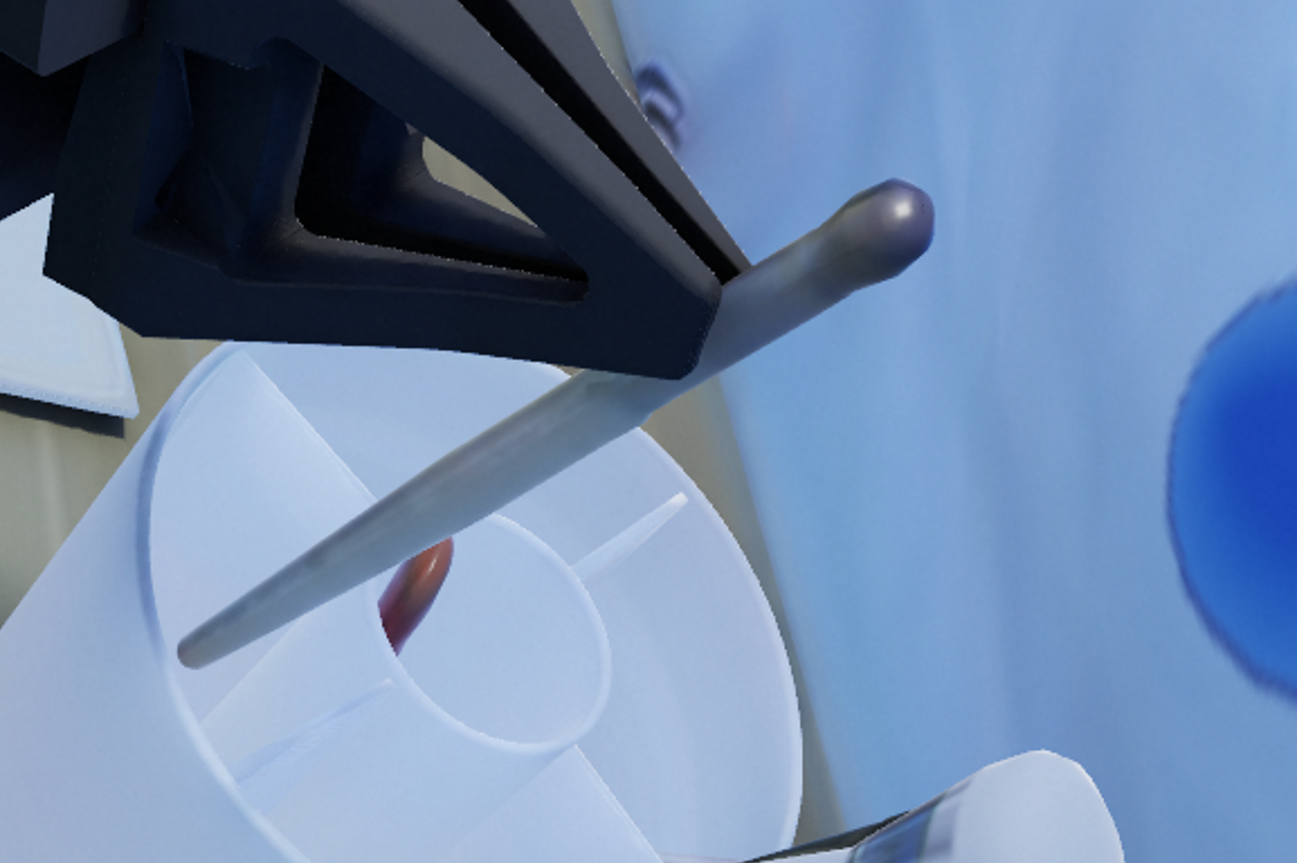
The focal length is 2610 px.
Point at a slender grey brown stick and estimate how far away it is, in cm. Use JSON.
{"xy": [814, 284], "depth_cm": 30.7}
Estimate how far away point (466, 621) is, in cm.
43.8
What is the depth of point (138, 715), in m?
0.372
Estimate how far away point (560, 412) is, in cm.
33.7
